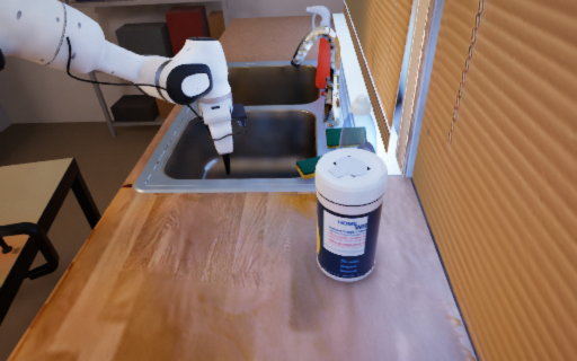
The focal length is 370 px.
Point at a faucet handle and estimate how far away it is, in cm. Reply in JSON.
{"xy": [334, 98], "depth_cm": 101.8}
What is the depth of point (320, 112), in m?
1.137
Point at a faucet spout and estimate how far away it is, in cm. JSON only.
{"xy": [318, 32], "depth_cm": 102.0}
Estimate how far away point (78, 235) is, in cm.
202.3
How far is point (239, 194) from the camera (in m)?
0.836
